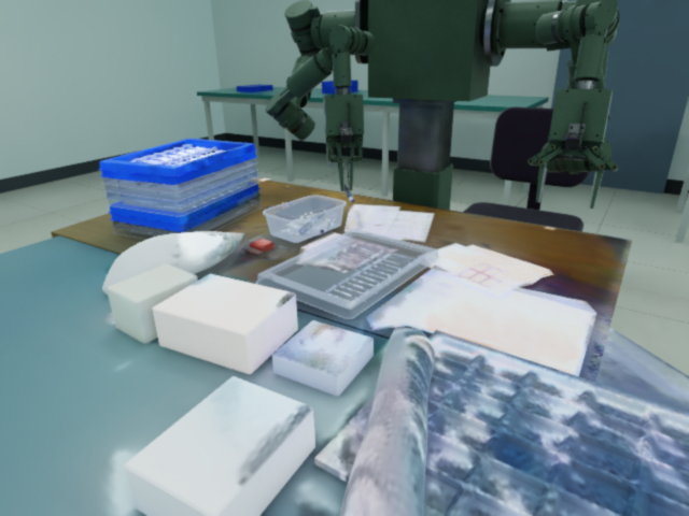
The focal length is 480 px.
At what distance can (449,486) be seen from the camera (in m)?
0.487

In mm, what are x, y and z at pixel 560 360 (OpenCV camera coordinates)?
(302, 144, 677)

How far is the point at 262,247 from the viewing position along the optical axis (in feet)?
3.432

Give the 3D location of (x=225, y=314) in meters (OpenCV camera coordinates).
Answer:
(-0.169, 0.080, 0.686)

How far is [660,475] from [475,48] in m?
1.037

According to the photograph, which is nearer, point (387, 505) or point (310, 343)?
point (387, 505)

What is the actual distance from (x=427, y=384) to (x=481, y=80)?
3.244 feet

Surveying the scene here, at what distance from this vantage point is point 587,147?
0.892m

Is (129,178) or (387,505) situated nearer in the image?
(387,505)

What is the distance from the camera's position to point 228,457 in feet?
1.508

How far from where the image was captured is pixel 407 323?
2.540 feet

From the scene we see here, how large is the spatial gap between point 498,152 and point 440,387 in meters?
1.921

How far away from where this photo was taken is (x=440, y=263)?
3.210ft

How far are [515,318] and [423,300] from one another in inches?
6.00

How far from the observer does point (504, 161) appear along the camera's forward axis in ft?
7.585

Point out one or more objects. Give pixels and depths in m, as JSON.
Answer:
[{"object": "white carton", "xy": [206, 327], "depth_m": 0.668}, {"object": "white box", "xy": [202, 474], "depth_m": 0.442}, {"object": "paper", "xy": [505, 277], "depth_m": 0.916}]

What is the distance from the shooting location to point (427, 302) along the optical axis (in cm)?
83.4

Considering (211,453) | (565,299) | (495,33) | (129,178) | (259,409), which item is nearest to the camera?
(211,453)
